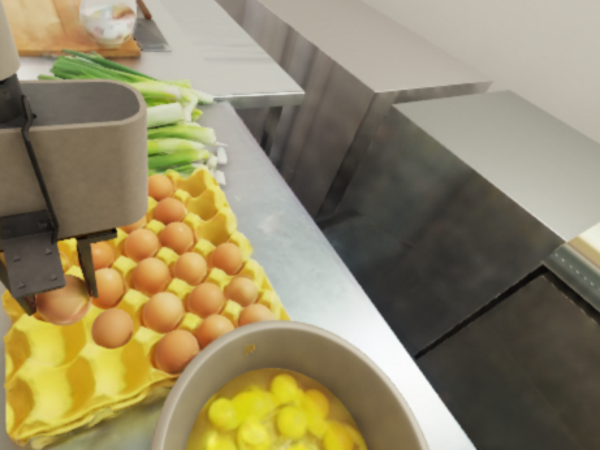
depth check: the leek located at column 189, row 154 vs the brown egg located at column 195, row 275, which is farther Answer: My answer is the leek.
Which is farther from the spot the photo was taken from, the point at column 391, row 70 or the point at column 22, row 22? Answer: My answer is the point at column 391, row 70.
how far is it the point at column 22, row 22 to the leek located at column 189, row 154 Answer: Roughly 648 millimetres.
